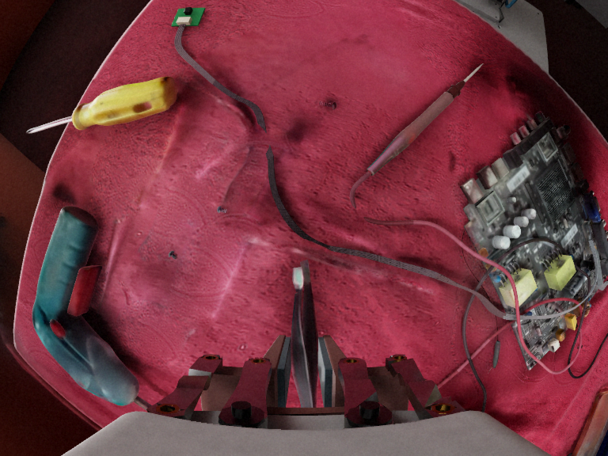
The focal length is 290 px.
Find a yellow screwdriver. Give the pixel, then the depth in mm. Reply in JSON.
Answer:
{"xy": [160, 98], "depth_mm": 170}

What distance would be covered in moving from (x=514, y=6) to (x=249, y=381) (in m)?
1.064

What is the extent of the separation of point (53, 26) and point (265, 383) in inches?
77.95

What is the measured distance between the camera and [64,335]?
156 millimetres

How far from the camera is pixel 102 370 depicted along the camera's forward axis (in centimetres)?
16.3

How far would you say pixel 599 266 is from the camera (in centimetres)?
17.8

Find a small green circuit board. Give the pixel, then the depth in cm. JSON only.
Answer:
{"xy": [195, 17], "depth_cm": 19.0}

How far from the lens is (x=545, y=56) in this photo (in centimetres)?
54.5

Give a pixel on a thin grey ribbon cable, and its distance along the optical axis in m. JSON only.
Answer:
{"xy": [292, 222], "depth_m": 0.190}

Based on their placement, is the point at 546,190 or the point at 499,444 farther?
the point at 546,190

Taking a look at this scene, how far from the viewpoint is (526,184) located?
7.48 inches

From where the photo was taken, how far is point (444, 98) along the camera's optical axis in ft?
0.605

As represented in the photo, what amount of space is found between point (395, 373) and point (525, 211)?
186mm

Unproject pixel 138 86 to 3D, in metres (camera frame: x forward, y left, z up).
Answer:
(0.168, 0.116, 0.099)

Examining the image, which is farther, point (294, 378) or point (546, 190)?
point (546, 190)

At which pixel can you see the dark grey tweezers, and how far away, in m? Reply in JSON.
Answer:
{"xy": [300, 361], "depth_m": 0.160}

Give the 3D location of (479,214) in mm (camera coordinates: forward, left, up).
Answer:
(192, -130, 10)

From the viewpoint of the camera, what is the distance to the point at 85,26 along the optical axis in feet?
3.039

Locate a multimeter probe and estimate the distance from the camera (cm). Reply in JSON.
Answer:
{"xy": [406, 141], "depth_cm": 18.5}

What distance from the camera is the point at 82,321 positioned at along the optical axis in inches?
7.08

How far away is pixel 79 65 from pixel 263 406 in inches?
61.26

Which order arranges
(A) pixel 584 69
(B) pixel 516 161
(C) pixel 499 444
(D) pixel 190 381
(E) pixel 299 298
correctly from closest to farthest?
(C) pixel 499 444, (D) pixel 190 381, (E) pixel 299 298, (B) pixel 516 161, (A) pixel 584 69
